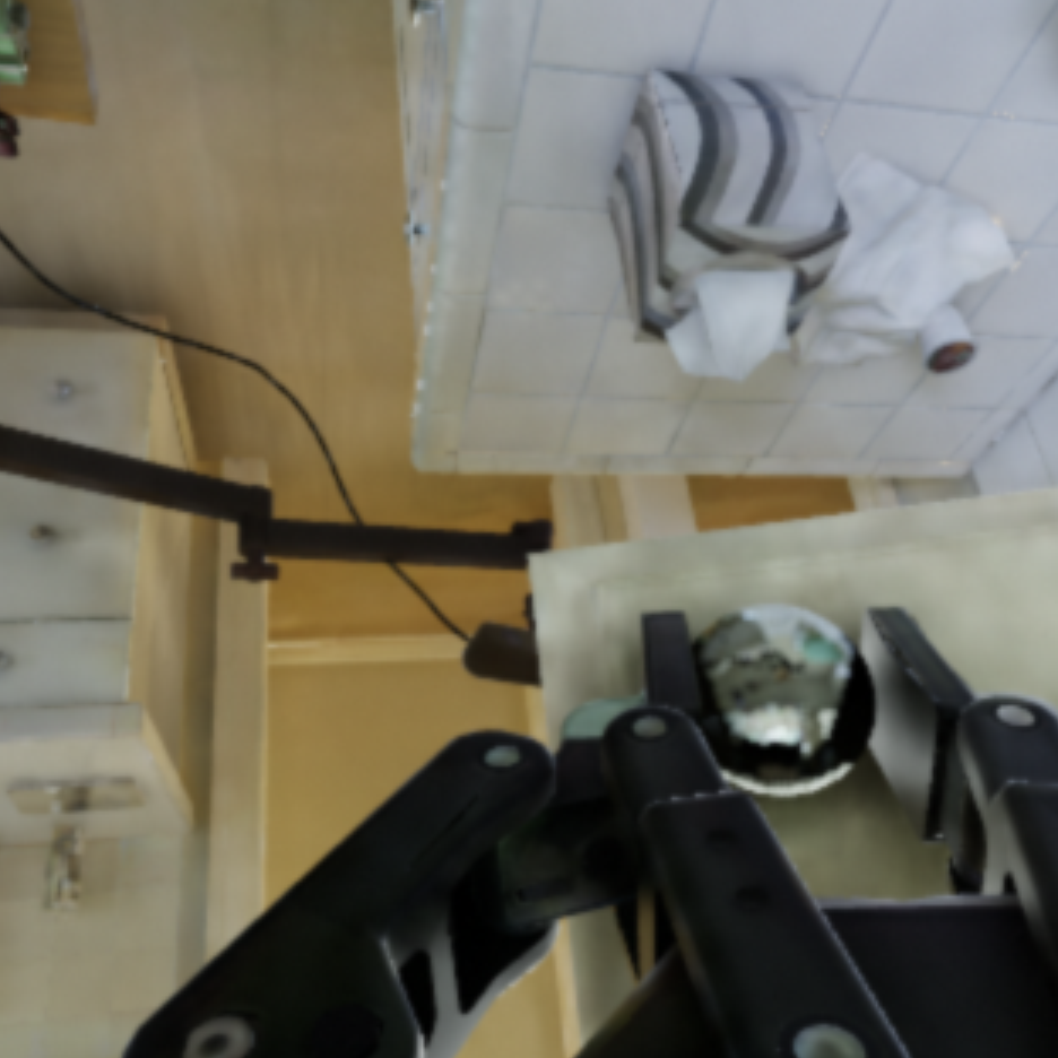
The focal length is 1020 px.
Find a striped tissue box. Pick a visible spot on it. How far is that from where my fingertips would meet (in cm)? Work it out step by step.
Where the fingertips would meet: pixel (768, 661), depth ≈ 17.3 cm
Striped tissue box: pixel (768, 211), depth ≈ 60.6 cm
Forward = object depth − fingertip depth = 60.6 − 17.3 = 43.3 cm
Right of the fingertips ≈ 7.5 cm
Down from the fingertips ≈ -22.6 cm
Total distance = √(forward² + right² + down²) = √(43.3² + 7.5² + (-22.6)²) = 49.4 cm
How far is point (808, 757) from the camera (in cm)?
15.0
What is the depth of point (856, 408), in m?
1.026
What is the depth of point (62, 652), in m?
1.637
